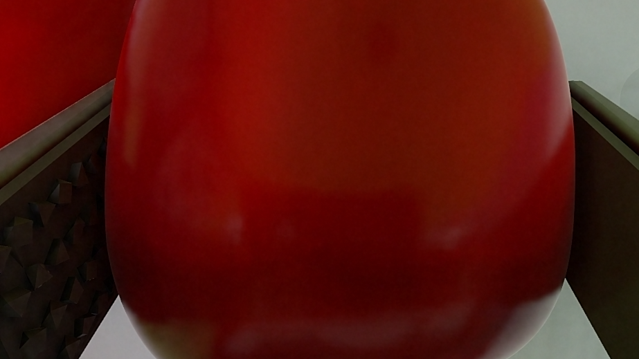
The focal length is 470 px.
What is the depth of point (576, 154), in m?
0.073
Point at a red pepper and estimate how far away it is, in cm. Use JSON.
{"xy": [268, 249], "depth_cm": 5.1}
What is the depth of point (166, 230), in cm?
5.1
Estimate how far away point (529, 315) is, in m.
0.060
